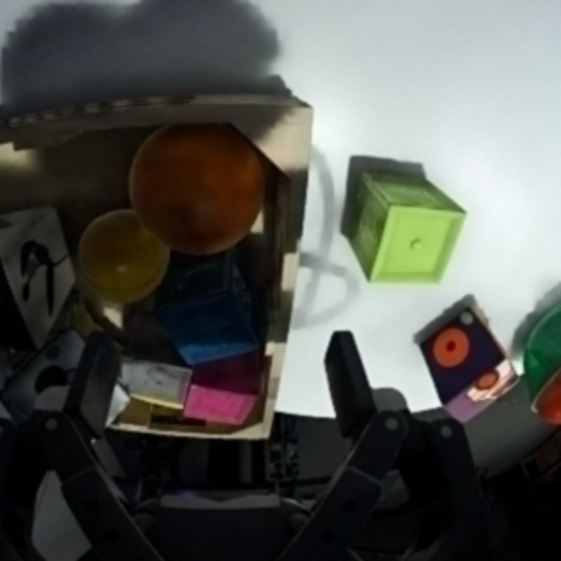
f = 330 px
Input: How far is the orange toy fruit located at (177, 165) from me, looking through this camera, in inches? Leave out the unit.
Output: 5.1
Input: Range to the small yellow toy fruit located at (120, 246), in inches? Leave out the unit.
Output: 6.4
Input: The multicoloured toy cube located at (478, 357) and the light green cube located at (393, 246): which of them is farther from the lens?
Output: multicoloured toy cube
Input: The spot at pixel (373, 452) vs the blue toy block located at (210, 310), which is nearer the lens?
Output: spot at pixel (373, 452)
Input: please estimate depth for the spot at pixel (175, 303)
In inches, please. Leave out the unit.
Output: 7.4
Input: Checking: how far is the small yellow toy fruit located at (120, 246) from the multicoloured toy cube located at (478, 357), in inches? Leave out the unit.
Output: 11.7
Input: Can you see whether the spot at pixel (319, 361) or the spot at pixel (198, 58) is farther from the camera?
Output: spot at pixel (319, 361)
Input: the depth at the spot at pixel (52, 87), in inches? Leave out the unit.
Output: 5.7
